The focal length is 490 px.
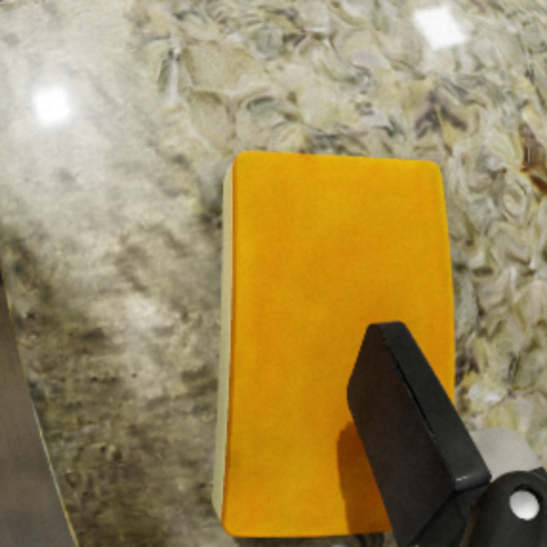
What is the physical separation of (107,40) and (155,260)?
0.085 meters

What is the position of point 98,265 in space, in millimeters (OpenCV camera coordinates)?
(-55, -1, 147)

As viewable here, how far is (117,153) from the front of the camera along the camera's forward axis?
15.3 cm

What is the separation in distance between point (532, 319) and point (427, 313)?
70 millimetres

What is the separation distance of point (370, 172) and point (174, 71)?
0.259 feet

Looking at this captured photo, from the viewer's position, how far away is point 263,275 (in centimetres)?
13.5

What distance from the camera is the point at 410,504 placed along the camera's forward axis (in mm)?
72

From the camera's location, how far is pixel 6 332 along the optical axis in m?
0.274

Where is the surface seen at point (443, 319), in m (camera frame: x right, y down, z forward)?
(0.052, 0.016, 0.146)

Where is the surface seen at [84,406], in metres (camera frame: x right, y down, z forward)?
(-0.055, 0.043, 0.140)

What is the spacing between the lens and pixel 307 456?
13.1 cm

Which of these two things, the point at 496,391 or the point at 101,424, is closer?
the point at 101,424

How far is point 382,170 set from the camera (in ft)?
0.486

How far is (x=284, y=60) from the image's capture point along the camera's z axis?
0.172m

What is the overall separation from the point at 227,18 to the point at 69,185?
0.090 meters

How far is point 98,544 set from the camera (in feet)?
0.443

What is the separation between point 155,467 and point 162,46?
0.146 m

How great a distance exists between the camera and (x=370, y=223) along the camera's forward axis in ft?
0.474

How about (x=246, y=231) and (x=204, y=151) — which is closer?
(x=246, y=231)
